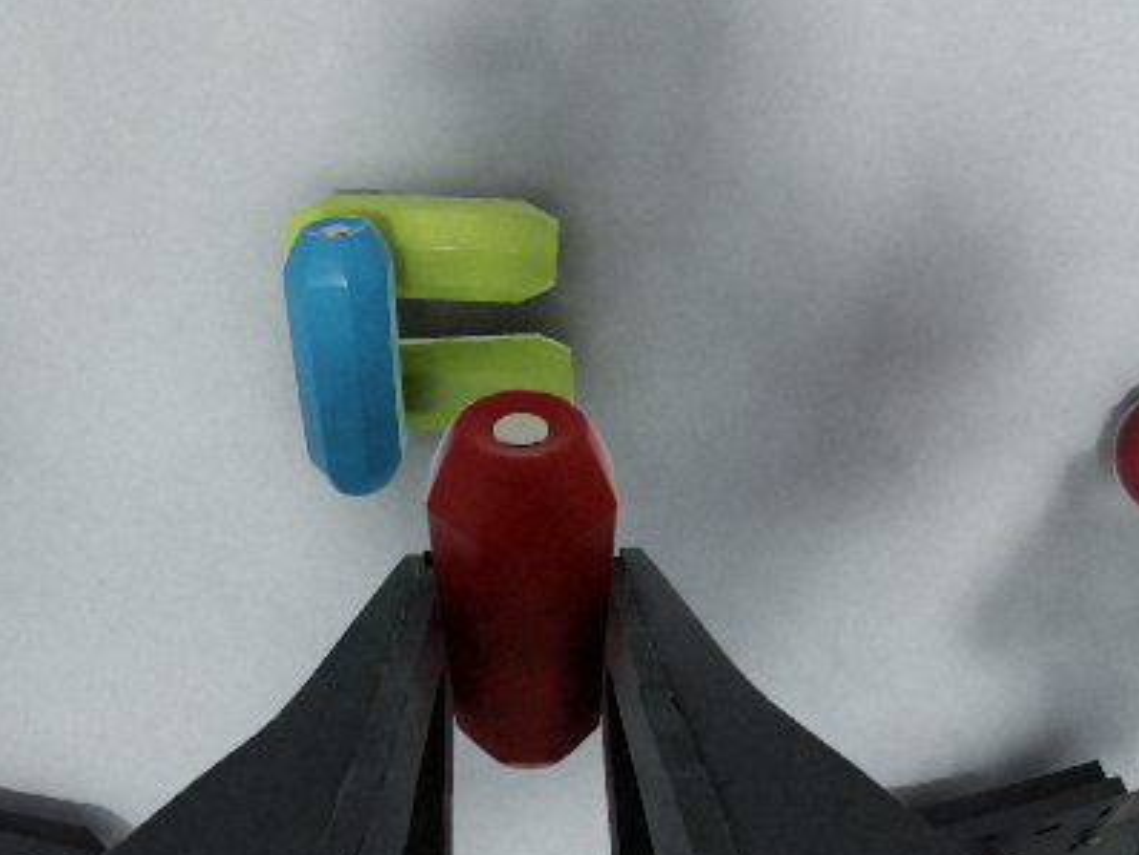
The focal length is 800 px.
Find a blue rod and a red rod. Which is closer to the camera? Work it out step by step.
Blue rod: at (348, 268), depth ≈ 12.4 cm
Red rod: at (503, 618), depth ≈ 7.6 cm
Depths: 7.6 < 12.4
Answer: red rod
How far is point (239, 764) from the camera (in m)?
0.048
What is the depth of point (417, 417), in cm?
15.9
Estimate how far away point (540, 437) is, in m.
0.074
